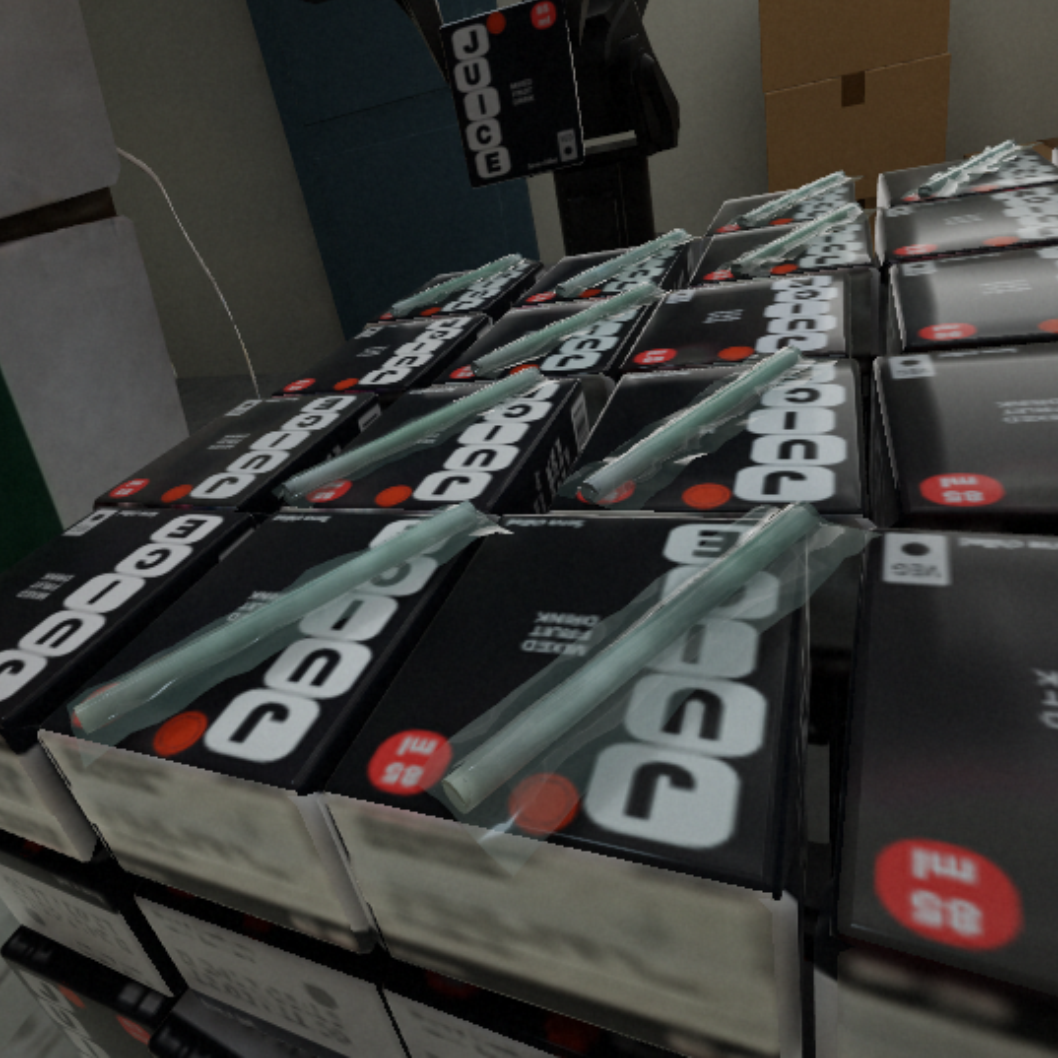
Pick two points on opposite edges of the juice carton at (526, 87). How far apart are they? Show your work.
Real size: about 4.8 cm
Edge pixels: (453, 103), (575, 77)
Size in pixels = sqrt((575 - 453)^2 + (103 - 77)^2) = 125 px
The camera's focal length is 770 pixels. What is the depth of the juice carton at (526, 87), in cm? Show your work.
Depth = focal length * real size / size in pixels = 770 * 4.8 / 125 = 29.6 cm
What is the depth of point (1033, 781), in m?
0.067
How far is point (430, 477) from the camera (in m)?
0.150
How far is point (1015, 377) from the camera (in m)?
0.130
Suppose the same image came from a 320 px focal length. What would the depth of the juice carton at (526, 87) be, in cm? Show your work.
Depth = focal length * real size / size in pixels = 320 * 4.8 / 125 = 12.3 cm
